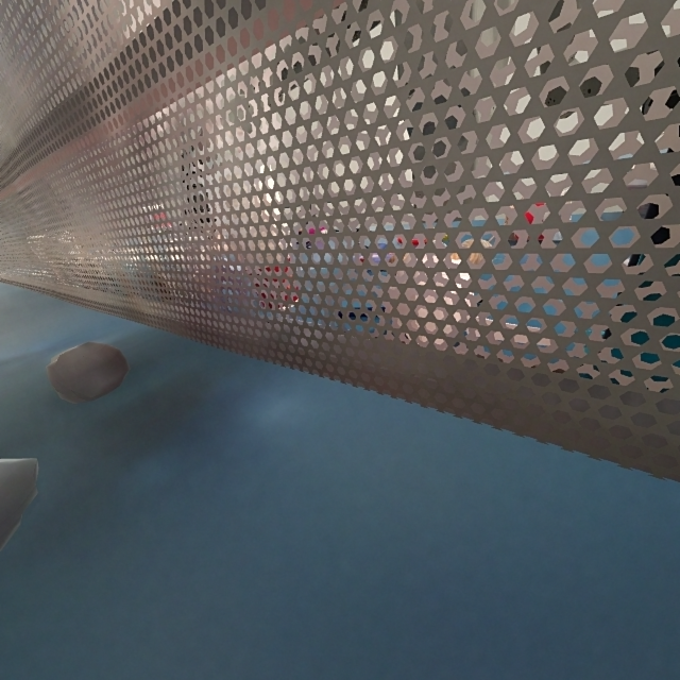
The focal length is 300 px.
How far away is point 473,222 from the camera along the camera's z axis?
2.329 ft

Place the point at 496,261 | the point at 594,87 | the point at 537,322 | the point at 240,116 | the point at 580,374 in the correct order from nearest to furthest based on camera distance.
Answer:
1. the point at 580,374
2. the point at 537,322
3. the point at 496,261
4. the point at 594,87
5. the point at 240,116

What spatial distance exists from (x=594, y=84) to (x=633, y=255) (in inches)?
36.56

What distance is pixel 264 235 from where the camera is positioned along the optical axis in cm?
34.6

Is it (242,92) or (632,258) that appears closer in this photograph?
(632,258)

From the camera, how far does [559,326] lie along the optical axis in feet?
0.855

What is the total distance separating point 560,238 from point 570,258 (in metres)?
0.088

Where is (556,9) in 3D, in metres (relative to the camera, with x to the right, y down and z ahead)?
(0.502, -0.769, 0.702)

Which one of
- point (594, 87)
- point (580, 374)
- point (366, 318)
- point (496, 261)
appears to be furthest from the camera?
point (594, 87)

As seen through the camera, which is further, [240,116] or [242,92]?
[242,92]

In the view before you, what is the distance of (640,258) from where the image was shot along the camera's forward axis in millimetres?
156

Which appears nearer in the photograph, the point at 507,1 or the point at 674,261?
the point at 674,261

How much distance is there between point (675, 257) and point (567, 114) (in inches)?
42.09

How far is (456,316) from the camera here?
0.763 ft

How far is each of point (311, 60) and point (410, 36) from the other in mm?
363

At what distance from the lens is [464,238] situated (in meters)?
0.588

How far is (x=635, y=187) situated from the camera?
0.492 metres

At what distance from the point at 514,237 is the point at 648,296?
1.280 feet

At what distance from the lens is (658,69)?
49.1cm

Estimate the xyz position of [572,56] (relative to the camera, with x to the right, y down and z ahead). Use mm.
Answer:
(627, -764, 815)

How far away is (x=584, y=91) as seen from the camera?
761 mm

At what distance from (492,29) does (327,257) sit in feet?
2.241

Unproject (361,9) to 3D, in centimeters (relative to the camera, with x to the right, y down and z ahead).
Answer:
(5.9, -89.2, 81.4)
